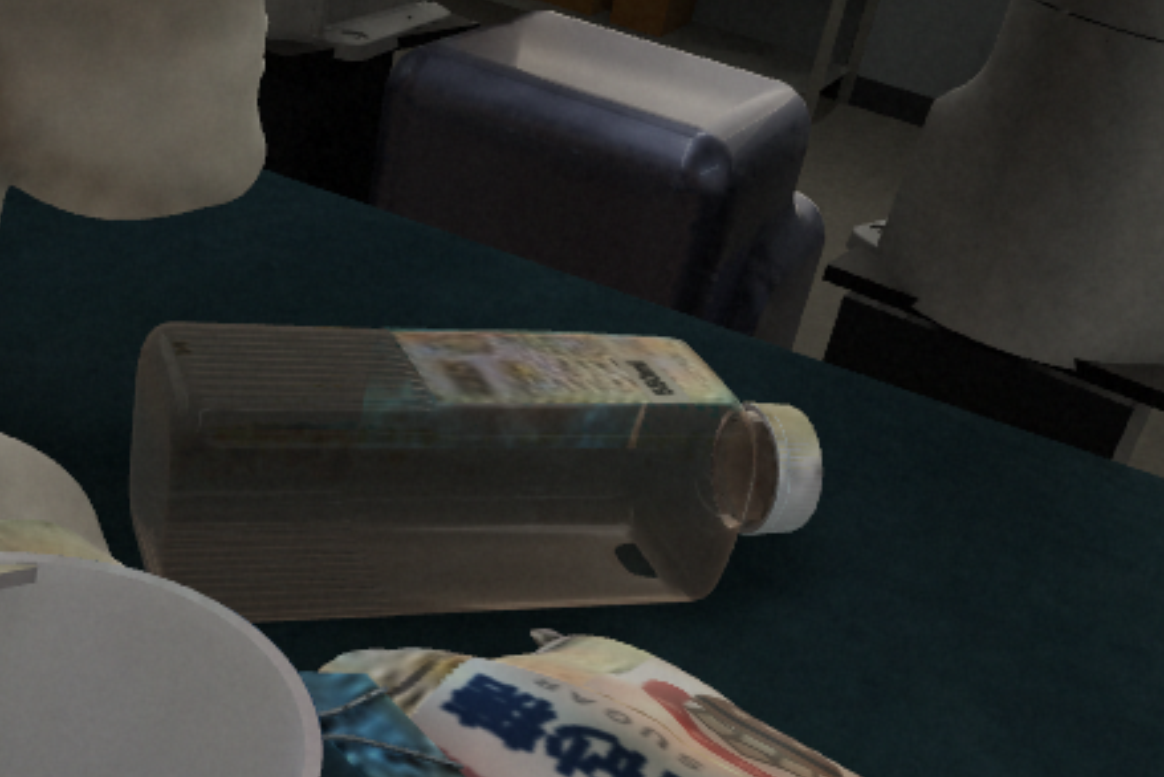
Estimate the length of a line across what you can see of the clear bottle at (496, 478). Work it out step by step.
Real span ≈ 18.1 cm
Edge pixels: (130, 469), (774, 485)
Apparent span = √((774 − 130)² + (485 − 469)²) = 644 px
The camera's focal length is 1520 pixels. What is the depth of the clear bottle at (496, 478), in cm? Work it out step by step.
Distance from the camera = focal length × real span / apparent span = 1520 × 18.1 / 644 = 42.7 cm
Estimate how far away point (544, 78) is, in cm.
81.8
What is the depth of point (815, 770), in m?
0.32
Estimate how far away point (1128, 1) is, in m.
0.62
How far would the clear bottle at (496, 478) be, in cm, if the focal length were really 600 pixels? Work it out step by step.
Distance from the camera = focal length × real span / apparent span = 600 × 18.1 / 644 = 16.9 cm
